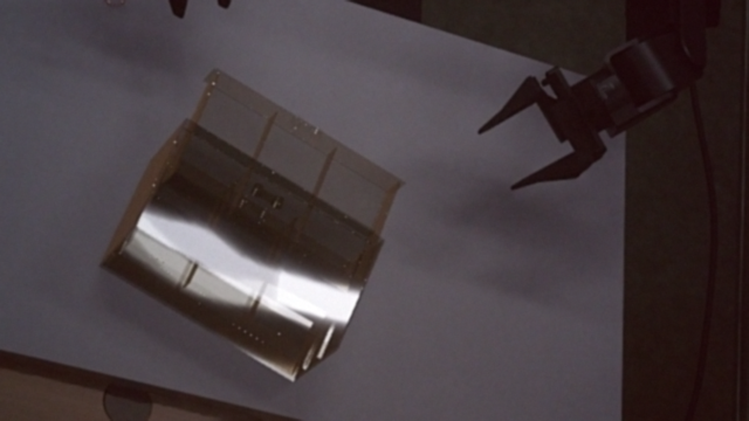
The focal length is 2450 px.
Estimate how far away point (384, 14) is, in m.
2.702
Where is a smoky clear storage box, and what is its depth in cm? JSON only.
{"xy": [249, 170], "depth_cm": 241.8}
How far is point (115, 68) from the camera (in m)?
2.512
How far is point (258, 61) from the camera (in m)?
2.599
